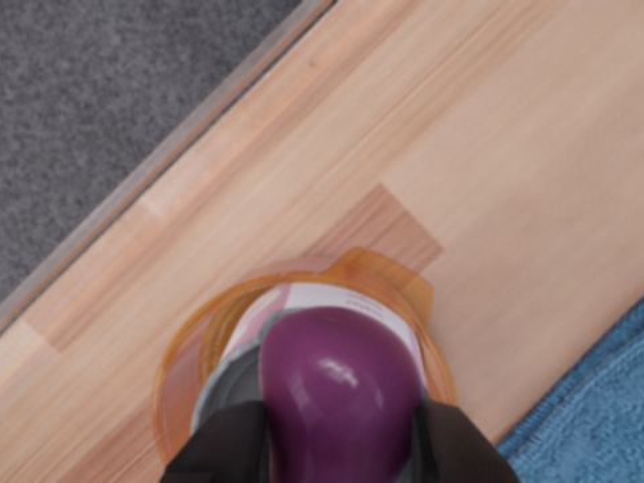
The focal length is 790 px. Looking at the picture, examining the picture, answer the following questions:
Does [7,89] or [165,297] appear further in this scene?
[7,89]

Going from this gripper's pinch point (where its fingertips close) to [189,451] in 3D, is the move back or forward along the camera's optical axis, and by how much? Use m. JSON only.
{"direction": "back", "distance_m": 0.027}

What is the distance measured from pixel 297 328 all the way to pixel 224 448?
30mm

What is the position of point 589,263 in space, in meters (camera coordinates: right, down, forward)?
(0.087, 0.007, 0.254)

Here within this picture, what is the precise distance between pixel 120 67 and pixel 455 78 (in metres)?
0.664

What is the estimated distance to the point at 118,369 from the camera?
0.270 m

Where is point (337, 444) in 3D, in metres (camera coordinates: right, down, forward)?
(0.003, 0.043, 0.167)

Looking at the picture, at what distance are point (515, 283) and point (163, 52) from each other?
25.97 inches

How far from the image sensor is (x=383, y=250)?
10.10 inches

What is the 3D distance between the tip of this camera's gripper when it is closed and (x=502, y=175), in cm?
11.0

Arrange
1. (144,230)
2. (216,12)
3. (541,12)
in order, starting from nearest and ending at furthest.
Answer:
(541,12)
(144,230)
(216,12)

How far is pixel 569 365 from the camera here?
26.1cm

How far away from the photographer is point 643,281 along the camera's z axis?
25.4 centimetres

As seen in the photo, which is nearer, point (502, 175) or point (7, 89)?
point (502, 175)

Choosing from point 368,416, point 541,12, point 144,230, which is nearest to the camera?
point 368,416

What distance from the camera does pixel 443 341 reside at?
26.2 centimetres

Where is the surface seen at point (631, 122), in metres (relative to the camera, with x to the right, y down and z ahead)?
(0.096, -0.037, 0.244)

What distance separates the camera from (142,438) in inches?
10.80

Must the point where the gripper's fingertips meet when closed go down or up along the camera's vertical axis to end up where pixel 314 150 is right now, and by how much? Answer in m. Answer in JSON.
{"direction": "up", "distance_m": 0.075}

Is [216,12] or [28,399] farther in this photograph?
[216,12]

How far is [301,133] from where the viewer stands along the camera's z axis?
25.0cm

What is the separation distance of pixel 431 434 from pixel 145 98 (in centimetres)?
74.6

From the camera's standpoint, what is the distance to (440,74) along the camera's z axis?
0.801 feet

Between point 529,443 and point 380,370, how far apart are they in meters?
0.115

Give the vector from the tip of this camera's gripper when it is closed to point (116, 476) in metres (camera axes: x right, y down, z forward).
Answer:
(-0.076, 0.035, 0.097)

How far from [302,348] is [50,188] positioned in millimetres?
768

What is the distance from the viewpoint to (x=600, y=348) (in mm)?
255
